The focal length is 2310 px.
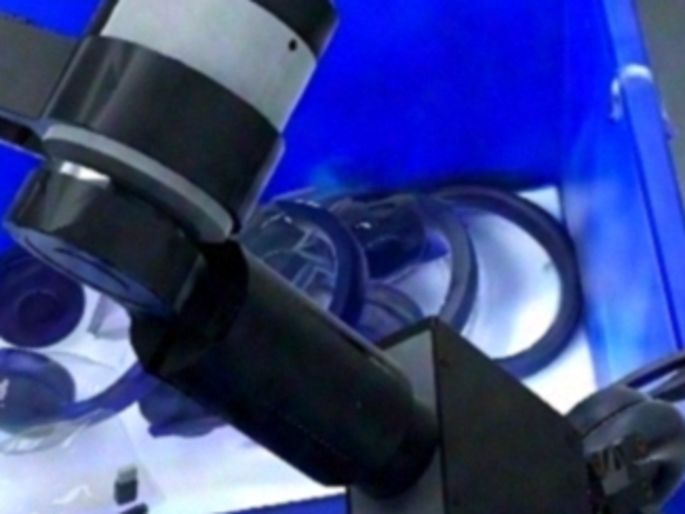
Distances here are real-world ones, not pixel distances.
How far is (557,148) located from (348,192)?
0.15 m

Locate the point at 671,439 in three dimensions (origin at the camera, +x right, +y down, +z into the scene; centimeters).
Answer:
(13.4, 7.4, 93.9)

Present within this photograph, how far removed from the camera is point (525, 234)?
5.278 ft

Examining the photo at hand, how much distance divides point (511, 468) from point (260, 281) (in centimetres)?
13.9

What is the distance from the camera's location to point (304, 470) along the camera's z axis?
2.387 feet

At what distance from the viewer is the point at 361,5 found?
150.7 cm

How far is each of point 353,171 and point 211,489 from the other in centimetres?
25.5

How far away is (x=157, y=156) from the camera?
0.64 metres

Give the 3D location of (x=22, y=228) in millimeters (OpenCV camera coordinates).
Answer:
(-90, -8, 651)

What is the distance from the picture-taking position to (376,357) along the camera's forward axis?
2.375ft

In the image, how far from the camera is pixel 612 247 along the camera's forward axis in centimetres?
138.1

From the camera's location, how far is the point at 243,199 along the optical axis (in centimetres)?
65.7

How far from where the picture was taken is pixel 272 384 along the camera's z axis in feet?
2.26

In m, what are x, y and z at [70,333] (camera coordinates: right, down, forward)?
(-0.188, 0.053, 1.597)

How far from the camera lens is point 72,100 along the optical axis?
651 mm
